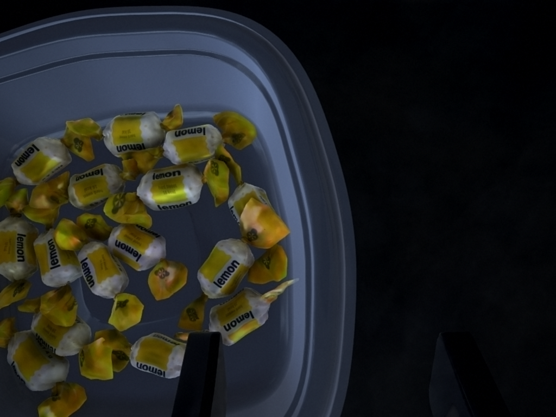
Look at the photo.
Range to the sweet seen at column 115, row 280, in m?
Roughly 0.212 m

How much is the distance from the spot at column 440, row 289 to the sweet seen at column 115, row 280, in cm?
Roughly 13.1 cm

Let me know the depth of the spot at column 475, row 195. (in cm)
Roughly 21.1 cm

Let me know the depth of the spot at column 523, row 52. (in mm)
Roughly 217 mm

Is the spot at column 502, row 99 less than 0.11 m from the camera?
No

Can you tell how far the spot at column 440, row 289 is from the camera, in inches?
Roughly 8.2 in

